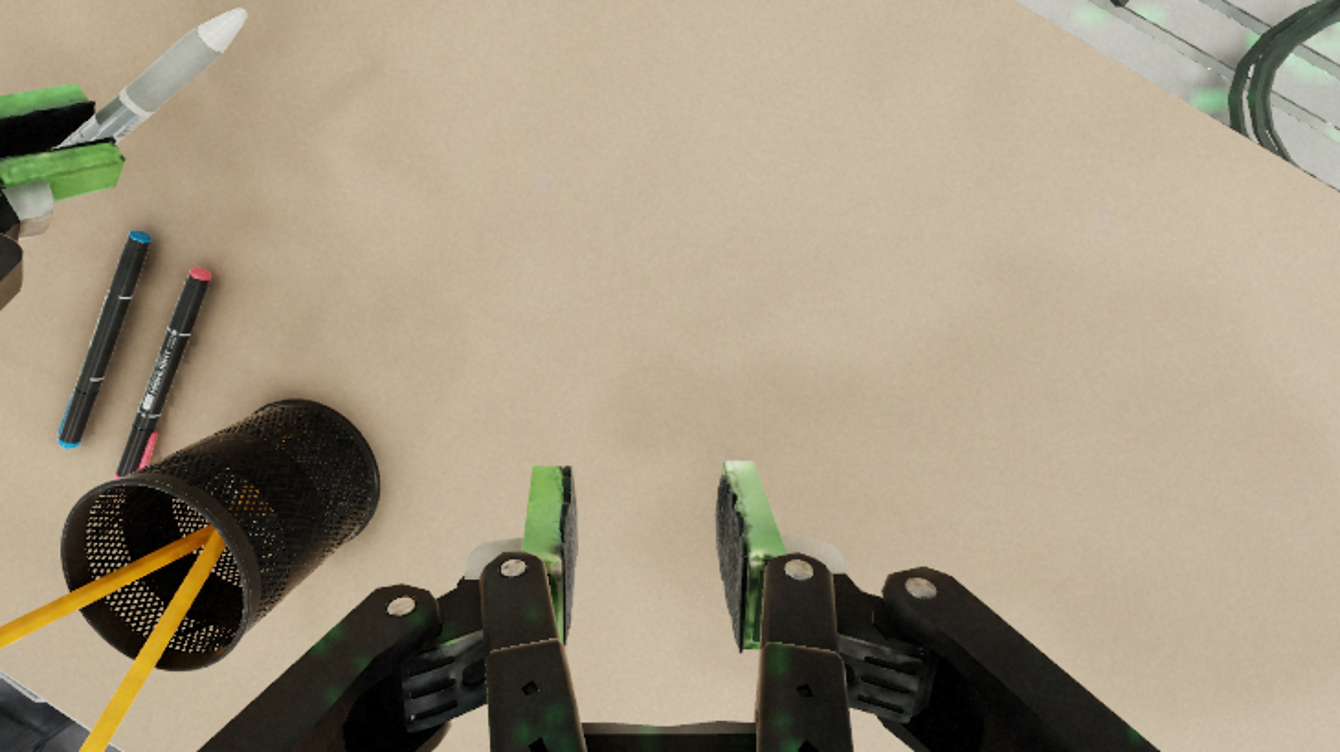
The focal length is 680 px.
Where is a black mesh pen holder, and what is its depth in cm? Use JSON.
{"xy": [320, 510], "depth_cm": 30.3}
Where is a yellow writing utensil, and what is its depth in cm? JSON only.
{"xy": [43, 615], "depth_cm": 25.4}
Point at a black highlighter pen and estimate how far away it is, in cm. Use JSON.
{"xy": [177, 343], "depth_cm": 34.3}
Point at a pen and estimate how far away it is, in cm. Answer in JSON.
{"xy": [212, 44], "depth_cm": 22.4}
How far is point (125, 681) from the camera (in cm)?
26.0
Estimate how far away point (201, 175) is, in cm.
33.1
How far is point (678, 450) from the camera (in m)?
0.32
